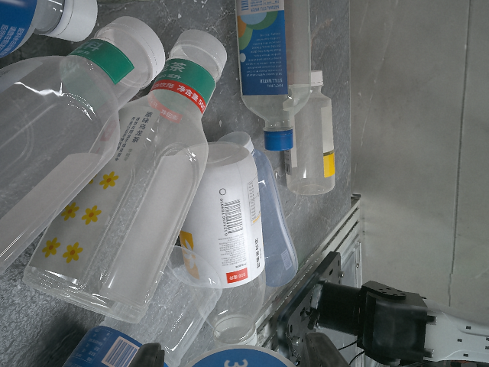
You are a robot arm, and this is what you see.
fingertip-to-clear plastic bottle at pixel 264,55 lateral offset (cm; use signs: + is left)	-4.4
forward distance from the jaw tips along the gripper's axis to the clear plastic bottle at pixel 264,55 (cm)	33.5
